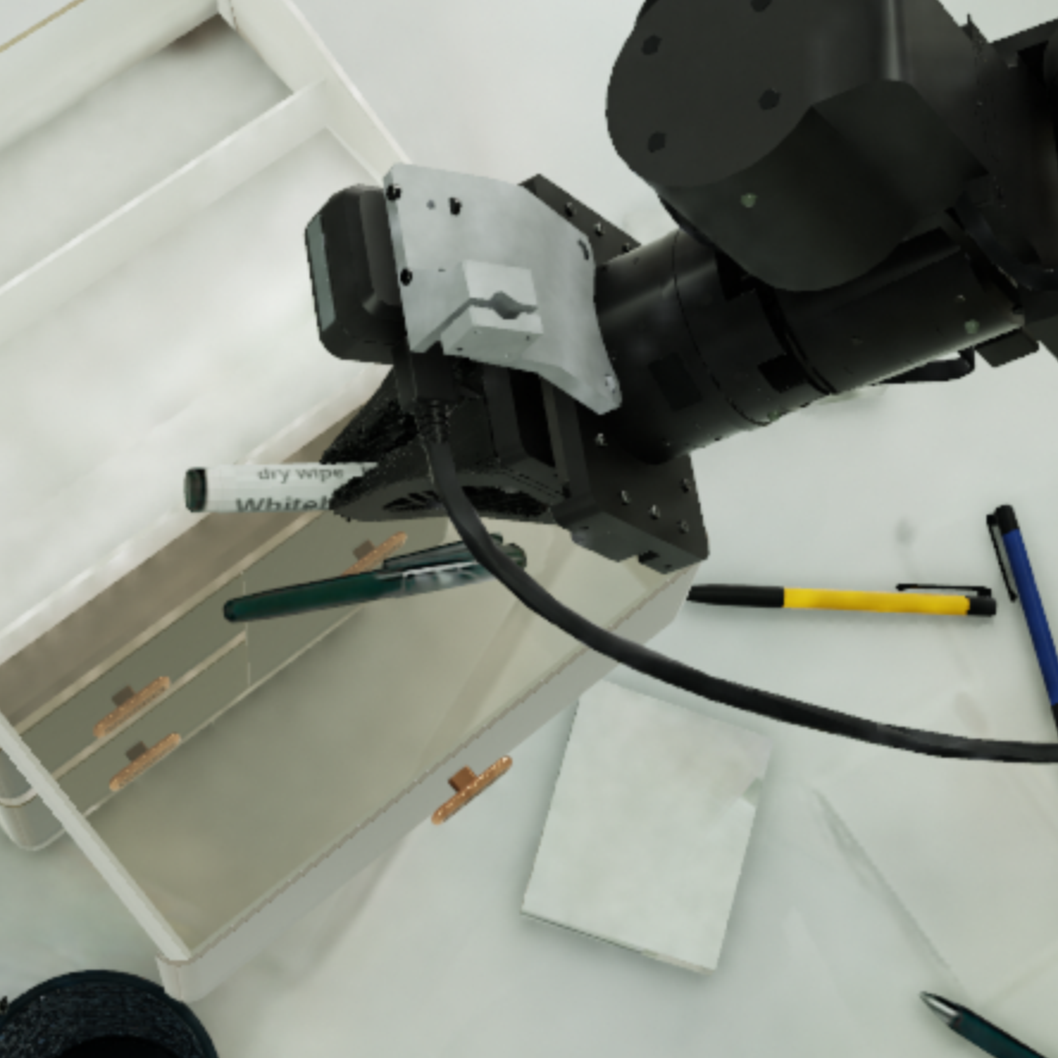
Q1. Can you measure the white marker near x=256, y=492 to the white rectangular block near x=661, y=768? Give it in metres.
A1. Around 0.292m.

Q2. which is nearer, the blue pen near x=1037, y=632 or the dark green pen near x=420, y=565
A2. The dark green pen.

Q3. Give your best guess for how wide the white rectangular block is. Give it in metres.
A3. Around 0.079m.

